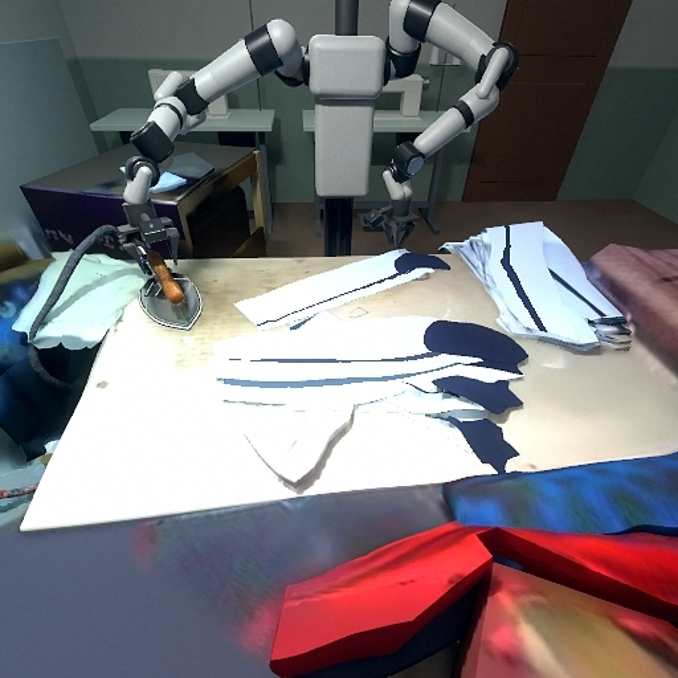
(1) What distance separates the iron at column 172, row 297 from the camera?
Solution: around 799 mm
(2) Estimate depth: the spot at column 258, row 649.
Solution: around 434 mm
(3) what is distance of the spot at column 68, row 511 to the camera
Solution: around 536 mm
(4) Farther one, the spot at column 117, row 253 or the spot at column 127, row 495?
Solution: the spot at column 117, row 253
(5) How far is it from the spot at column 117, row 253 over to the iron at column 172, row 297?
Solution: around 645 mm
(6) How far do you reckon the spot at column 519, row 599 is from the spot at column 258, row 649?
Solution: around 291 mm
